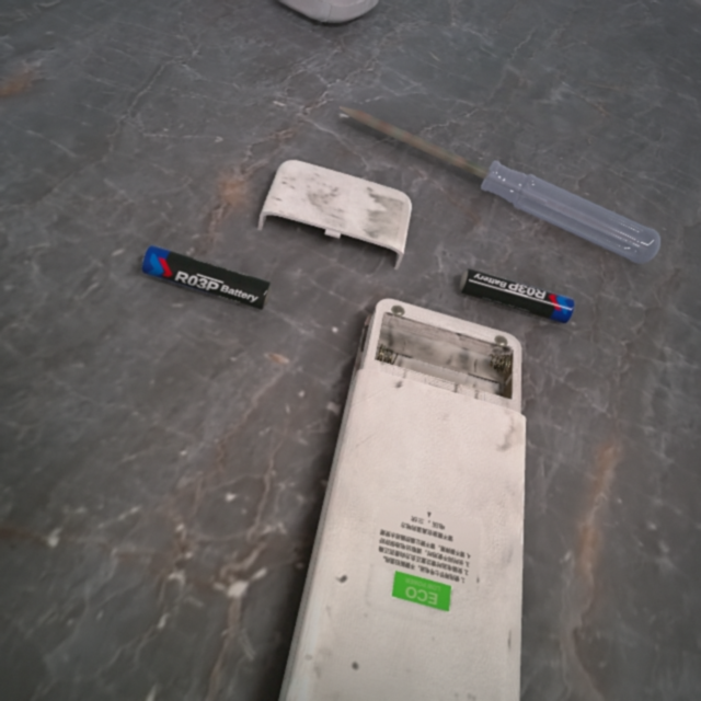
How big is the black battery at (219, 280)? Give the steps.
True size ~ 4.3 cm
Edge pixels: (143, 257), (269, 296)
Apparent size = sqrt((269 - 143)**2 + (296 - 257)**2) = 132 px
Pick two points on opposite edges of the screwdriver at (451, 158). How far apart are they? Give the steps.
True size ~ 14.8 cm
Edge pixels: (340, 109), (657, 251)
Apparent size = sqrt((657 - 340)**2 + (251 - 109)**2) = 347 px
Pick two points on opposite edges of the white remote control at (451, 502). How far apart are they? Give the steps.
True size ~ 5.7 cm
Edge pixels: (324, 499), (523, 504)
Apparent size = sqrt((523 - 324)**2 + (504 - 499)**2) = 199 px
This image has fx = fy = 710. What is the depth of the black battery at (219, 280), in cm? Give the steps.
Distance = focal length * true size / apparent size = 710 * 4.3 / 132 = 23.1 cm
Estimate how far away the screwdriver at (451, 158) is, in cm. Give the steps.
Distance = focal length * true size / apparent size = 710 * 14.8 / 347 = 30.3 cm
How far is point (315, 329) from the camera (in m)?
0.244
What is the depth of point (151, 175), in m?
0.272
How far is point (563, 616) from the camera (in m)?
0.200
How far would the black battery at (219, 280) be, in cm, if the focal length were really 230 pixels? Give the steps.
Distance = focal length * true size / apparent size = 230 * 4.3 / 132 = 7.5 cm
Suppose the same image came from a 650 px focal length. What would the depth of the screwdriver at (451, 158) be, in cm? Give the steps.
Distance = focal length * true size / apparent size = 650 * 14.8 / 347 = 27.7 cm
